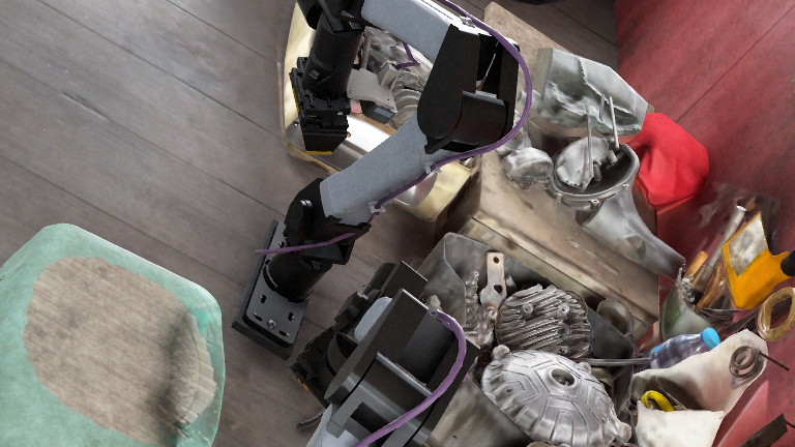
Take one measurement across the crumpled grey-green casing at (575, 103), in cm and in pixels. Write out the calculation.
True span ≈ 13.2 cm
Opposite edges: (549, 132), (610, 67)
Span in pixels = √((610 - 549)² + (132 - 67)²) = 89 px
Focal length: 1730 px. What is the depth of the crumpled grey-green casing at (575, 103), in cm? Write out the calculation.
Distance = focal length · true span / span in pixels = 1730 · 13.2 / 89 = 256.6 cm
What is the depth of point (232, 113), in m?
2.40
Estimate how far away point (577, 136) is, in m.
2.64
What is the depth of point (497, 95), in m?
1.92
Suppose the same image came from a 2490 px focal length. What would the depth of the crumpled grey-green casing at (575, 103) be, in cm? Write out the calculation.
Distance = focal length · true span / span in pixels = 2490 · 13.2 / 89 = 369.3 cm
